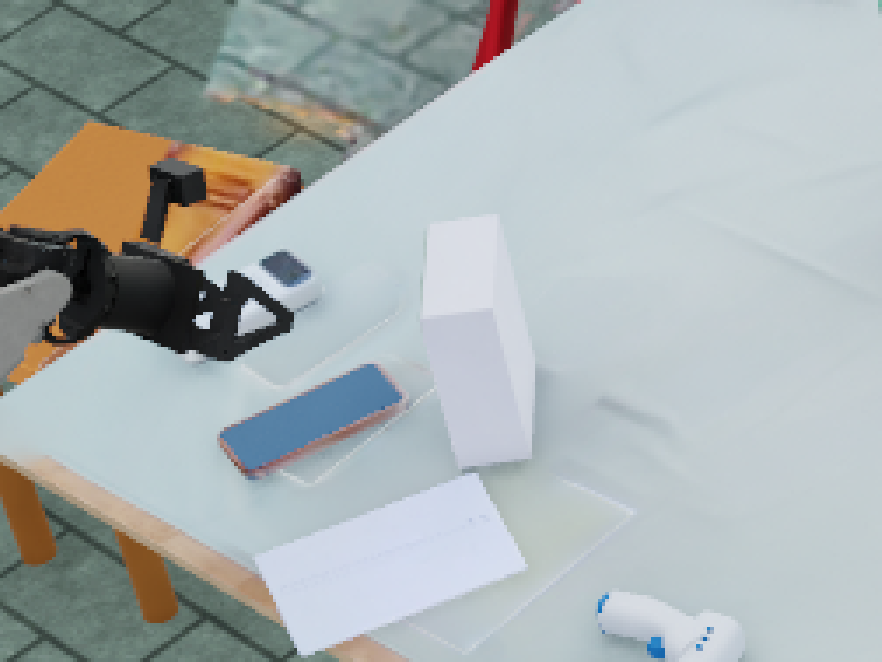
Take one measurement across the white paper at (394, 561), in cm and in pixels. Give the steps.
Physical size: about 21.3 cm
Edge pixels: (276, 607), (500, 521)
Apparent size = sqrt((500 - 276)^2 + (607 - 521)^2) = 240 px
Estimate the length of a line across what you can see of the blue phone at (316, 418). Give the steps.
Physical size: about 17.0 cm
Edge pixels: (231, 459), (395, 382)
Apparent size = sqrt((395 - 231)^2 + (459 - 382)^2) = 181 px
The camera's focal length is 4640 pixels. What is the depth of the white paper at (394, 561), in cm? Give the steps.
Distance from the camera = focal length * physical size / apparent size = 4640 * 21.3 / 240 = 411.8 cm
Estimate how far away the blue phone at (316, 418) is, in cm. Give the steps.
Distance from the camera = focal length * physical size / apparent size = 4640 * 17.0 / 181 = 435.8 cm
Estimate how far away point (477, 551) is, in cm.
407.9
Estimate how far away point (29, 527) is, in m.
5.01
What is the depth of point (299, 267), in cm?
440.5
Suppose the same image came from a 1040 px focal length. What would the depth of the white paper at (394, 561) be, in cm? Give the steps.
Distance from the camera = focal length * physical size / apparent size = 1040 * 21.3 / 240 = 92.3 cm
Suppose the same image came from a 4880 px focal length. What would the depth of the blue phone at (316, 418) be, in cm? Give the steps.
Distance from the camera = focal length * physical size / apparent size = 4880 * 17.0 / 181 = 458.3 cm
